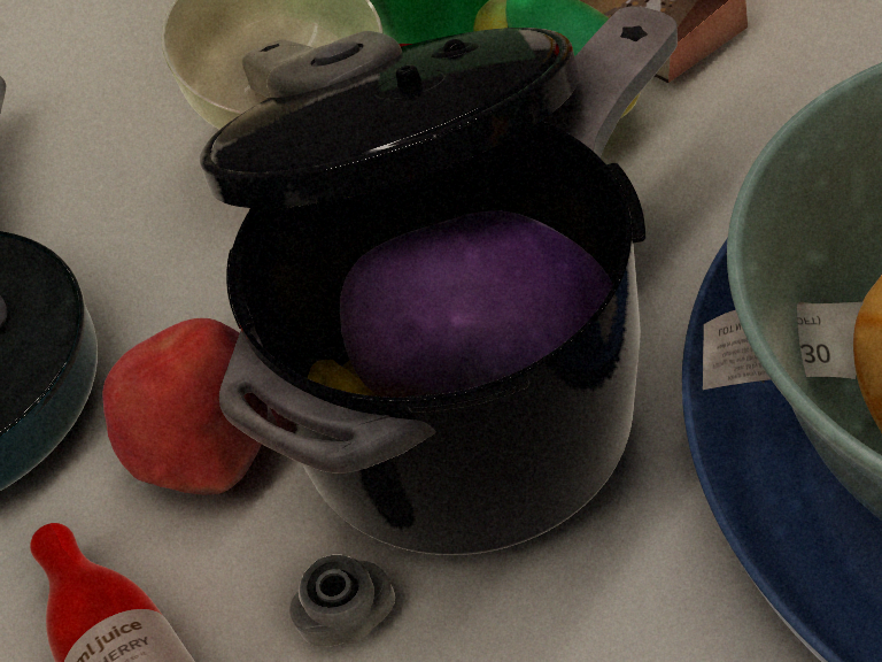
To grasp the small grey knob at (342, 584), the gripper must open about 29 millimetres.
